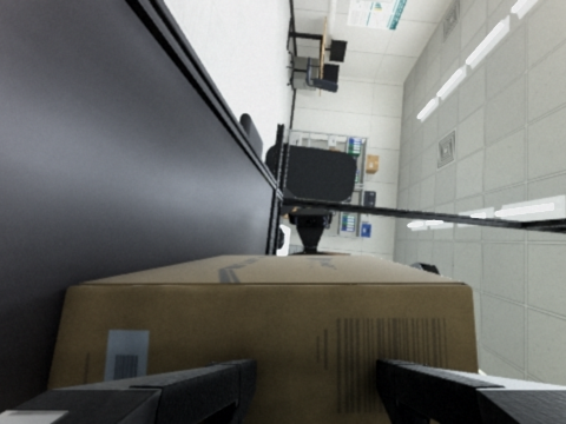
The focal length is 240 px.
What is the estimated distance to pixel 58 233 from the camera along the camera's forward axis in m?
0.126

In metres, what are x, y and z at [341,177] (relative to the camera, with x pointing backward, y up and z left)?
(-1.431, 0.211, -0.370)

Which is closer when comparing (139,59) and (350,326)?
(350,326)

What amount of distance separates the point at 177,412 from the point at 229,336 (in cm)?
5.9

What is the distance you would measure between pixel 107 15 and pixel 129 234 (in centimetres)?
12.0

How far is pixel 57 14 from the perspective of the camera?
0.116 m

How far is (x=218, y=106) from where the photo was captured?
25.8 cm

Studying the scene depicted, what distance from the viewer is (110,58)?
142 millimetres

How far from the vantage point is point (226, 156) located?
31.5 centimetres

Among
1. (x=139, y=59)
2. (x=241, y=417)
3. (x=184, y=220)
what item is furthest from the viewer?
(x=184, y=220)

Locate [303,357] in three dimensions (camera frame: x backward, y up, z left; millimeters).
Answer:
(-113, -69, -11)

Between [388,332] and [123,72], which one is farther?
[123,72]

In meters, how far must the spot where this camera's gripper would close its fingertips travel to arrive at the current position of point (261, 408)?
0.031

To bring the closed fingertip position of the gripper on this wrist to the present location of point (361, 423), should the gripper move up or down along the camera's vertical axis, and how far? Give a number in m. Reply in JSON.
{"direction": "down", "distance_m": 0.024}

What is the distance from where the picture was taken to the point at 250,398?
0.351 feet

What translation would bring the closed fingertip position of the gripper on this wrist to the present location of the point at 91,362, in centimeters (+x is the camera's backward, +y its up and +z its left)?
(-1.4, 0.3, 10.4)

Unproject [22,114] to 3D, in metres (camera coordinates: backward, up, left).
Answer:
(-0.108, 0.037, 0.098)

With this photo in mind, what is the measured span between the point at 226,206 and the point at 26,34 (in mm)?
236

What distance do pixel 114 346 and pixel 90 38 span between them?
14.8 cm

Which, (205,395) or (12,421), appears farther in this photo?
(205,395)

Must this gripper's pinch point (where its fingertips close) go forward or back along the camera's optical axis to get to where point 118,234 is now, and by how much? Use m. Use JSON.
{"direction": "forward", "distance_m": 0.049}

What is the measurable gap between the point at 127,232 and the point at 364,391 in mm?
163

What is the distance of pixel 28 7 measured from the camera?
10.6 cm

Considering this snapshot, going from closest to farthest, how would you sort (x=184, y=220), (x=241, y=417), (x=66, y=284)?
(x=241, y=417) < (x=66, y=284) < (x=184, y=220)

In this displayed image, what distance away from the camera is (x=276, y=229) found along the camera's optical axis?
0.772 meters

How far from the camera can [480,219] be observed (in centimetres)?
69.2

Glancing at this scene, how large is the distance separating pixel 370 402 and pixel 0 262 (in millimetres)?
161
